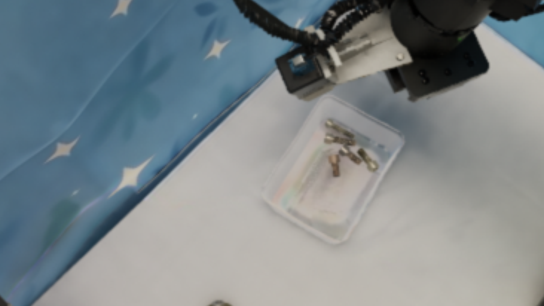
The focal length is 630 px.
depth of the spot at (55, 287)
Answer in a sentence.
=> That's 0.68 metres.
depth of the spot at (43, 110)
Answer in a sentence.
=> That's 0.43 metres.
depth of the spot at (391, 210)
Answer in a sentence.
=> That's 0.69 metres.
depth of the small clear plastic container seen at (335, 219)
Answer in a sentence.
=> That's 0.69 metres.
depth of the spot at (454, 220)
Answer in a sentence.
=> That's 0.68 metres.
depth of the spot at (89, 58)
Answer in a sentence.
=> That's 0.44 metres.
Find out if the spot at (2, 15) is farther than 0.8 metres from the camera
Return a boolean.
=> false
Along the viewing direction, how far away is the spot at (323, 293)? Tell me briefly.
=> Around 0.66 metres.
